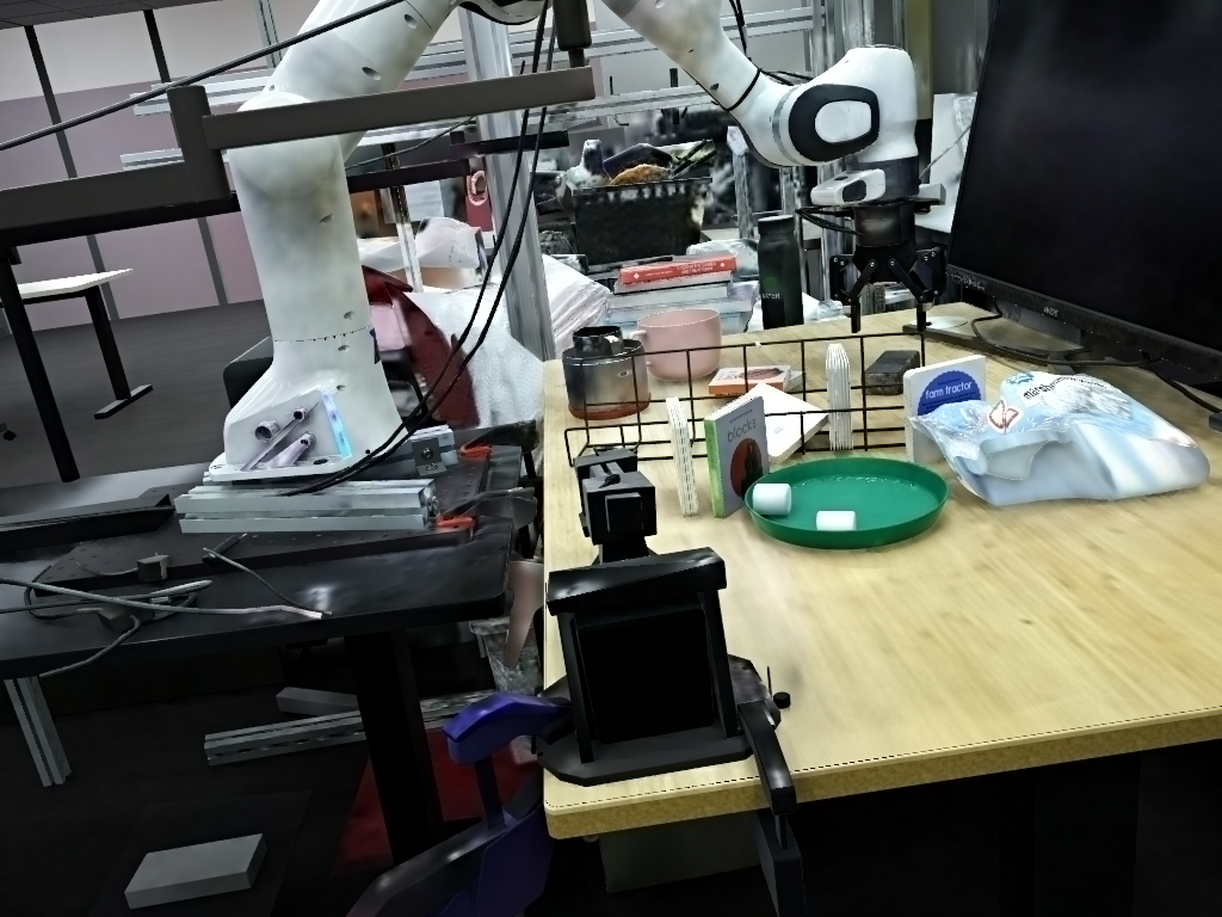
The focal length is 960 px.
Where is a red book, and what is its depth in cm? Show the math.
Location: (699, 265)
Opposite edges: (620, 274), (735, 259)
Size in pixels = √((735 − 620)² + (274 − 259)²) = 116 px
Real size ≈ 22.4 cm
Distance = focal length × real size ÷ size in pixels = 960 × 22.4 ÷ 116 = 185.4 cm
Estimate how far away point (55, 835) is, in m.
1.831
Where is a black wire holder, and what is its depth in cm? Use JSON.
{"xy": [881, 445], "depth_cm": 105.6}
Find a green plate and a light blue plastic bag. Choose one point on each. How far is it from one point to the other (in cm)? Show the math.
Green plate: at (903, 511), depth ≈ 87.9 cm
Light blue plastic bag: at (1044, 460), depth ≈ 86.1 cm
Difference in the image plane ≈ 12.9 cm
Depth difference = 87.9 − 86.1 = 1.8 cm
Straight-line distance = √(difference in the image plane² + depth difference²) = √(12.9² + 1.8²) = 13.0 cm
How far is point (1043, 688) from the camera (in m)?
0.606
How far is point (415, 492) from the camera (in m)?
1.003
